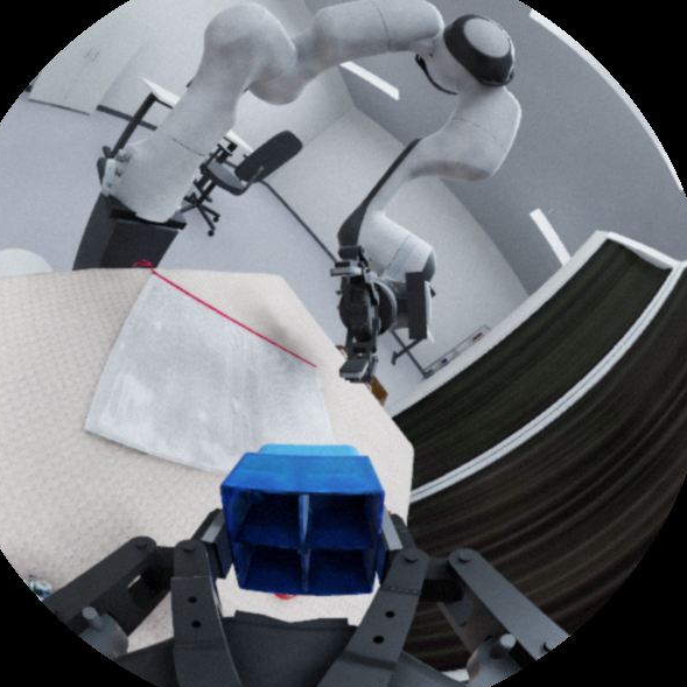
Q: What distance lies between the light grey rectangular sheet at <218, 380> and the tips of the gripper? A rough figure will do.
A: 24 cm
